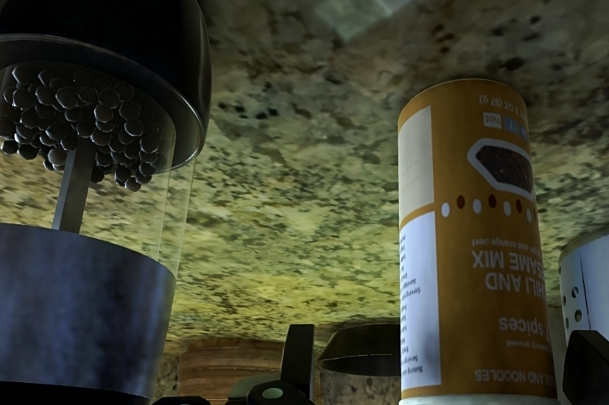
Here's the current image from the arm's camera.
- depth reading for the orange can located at (445,205) (centimetres): 16.2
- distance the small black skillet located at (340,353) to the brown ridged cylinder located at (212,363) (centimetres): 17.1
- the orange can located at (445,205) real width (centimetres): 4.4
